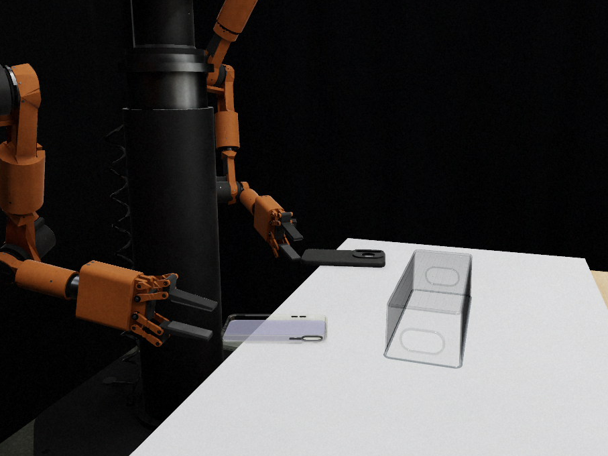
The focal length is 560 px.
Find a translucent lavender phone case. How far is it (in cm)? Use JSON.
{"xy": [296, 332], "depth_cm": 79.5}
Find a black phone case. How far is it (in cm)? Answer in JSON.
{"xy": [336, 254], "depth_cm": 113.0}
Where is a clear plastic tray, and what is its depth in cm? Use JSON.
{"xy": [427, 274], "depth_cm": 82.1}
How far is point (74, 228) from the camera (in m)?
1.87
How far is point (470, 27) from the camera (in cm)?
188.1
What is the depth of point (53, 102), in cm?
175.0
